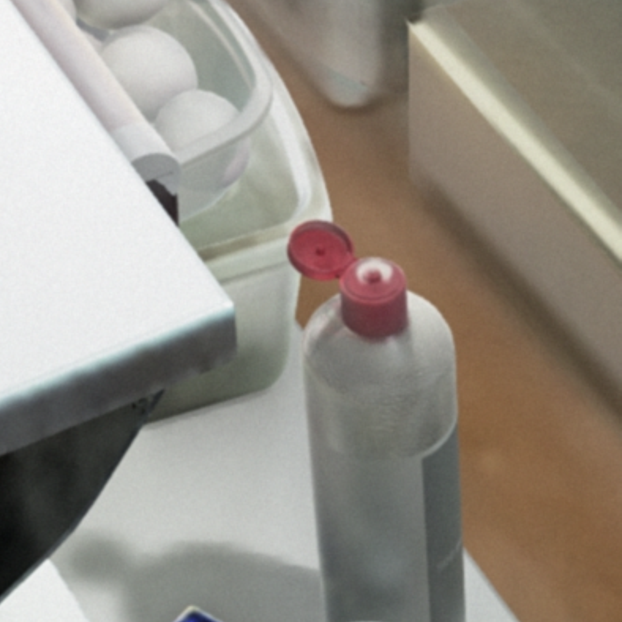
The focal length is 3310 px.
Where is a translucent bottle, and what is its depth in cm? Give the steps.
Pixel: (376, 531)
Opposite edges: (311, 482), (459, 476)
Apparent size = sqrt((459 - 311)**2 + (482 - 476)**2) = 148 px
Real size ~ 6.2 cm
Depth = focal length * real size / apparent size = 3310 * 6.2 / 148 = 138.7 cm
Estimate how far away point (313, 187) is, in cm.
151.2
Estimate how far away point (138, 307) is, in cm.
79.4
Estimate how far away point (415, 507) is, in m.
1.366
